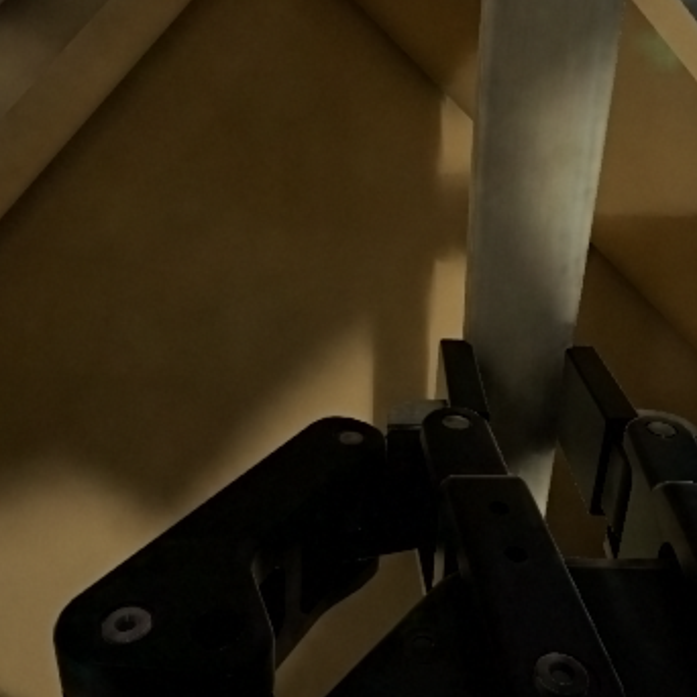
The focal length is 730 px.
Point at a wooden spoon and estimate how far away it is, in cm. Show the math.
Position in the image: (543, 70)
Endpoints: (470, 174), (597, 191)
Apparent size = sqrt((597 - 470)^2 + (191 - 174)^2) = 128 px
Physical size ≈ 2.7 cm
Depth = focal length * physical size / apparent size = 730 * 2.7 / 128 = 15.4 cm
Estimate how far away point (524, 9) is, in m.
0.15
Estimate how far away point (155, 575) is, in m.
0.09
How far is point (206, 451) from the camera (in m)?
0.25
